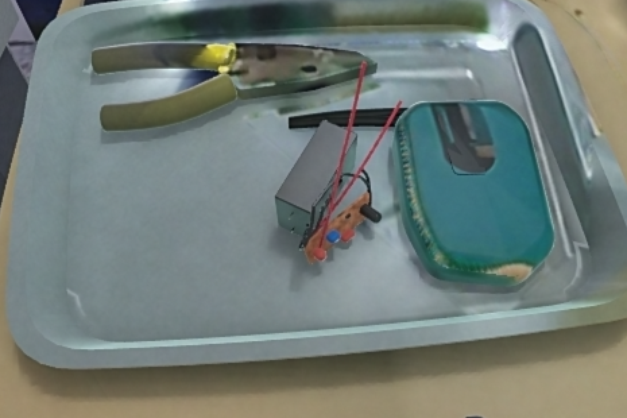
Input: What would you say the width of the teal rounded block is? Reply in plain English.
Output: Just about 7.1 cm.
